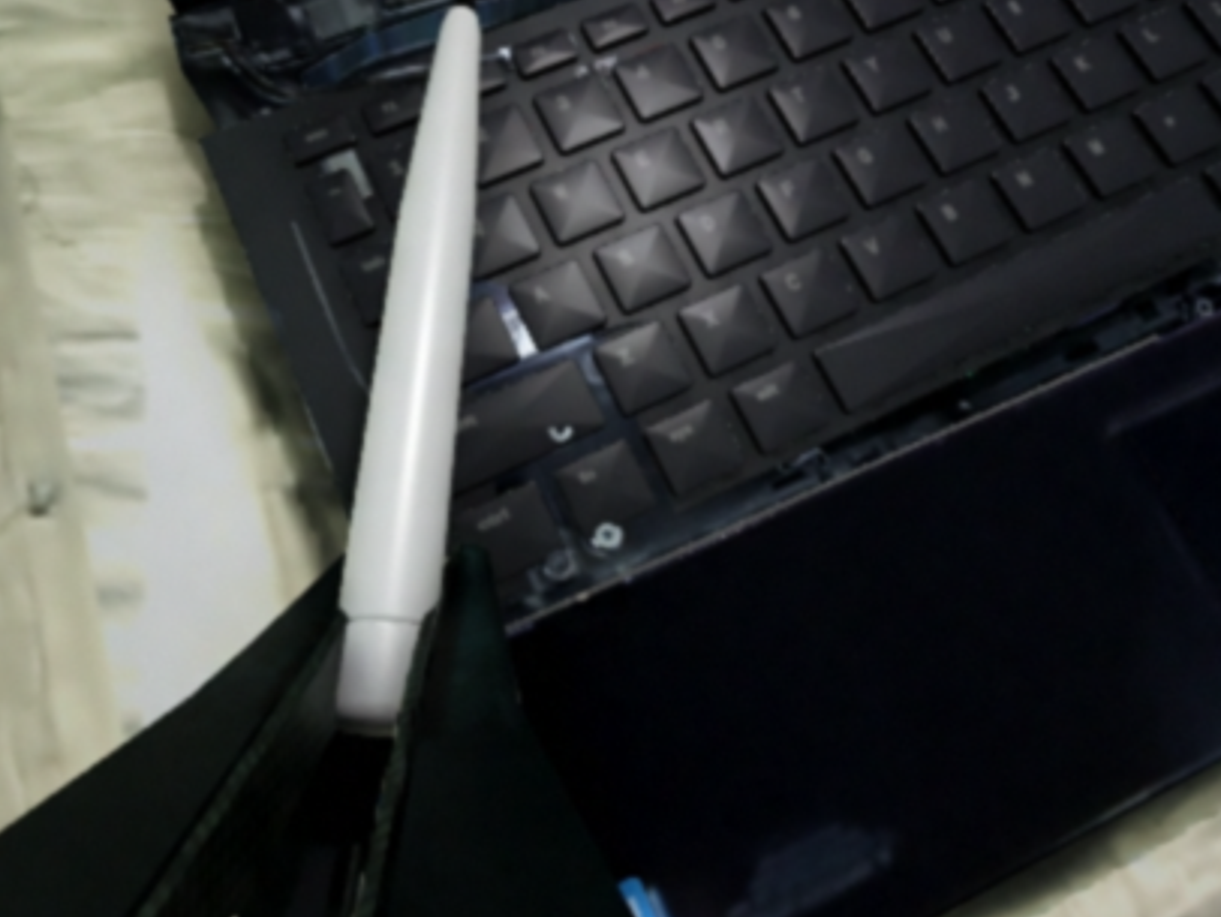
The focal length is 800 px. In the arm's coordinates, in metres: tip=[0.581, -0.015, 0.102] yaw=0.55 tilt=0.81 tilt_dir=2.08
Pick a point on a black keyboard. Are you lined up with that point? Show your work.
Black keyboard: pixel (1024, 64)
Going straight down, the gripper lands at: (446, 591)
Error right in the picture: about 0.134 m
Error up in the picture: about 0.123 m
Picture right, in the arm's axes = (cos(yaw), sin(yaw)) = (cos(0.55), sin(0.55)) = (0.853, 0.523)
Picture up, in the arm's axes = (-sin(yaw), cos(yaw)) = (-0.523, 0.853)
Move = error right * picture right + error up * picture up = 0.134 * (0.853, 0.523) + 0.123 * (-0.523, 0.853) = (0.050, 0.175) m
New position = tip + move = (0.581, -0.015) + (0.050, 0.175) = (0.631, 0.160) m
Distance to move = sqrt(0.050^2 + 0.175^2) = 0.182 m
Lined up (within 0.02 m)? 0.182 >= 0.02, so no
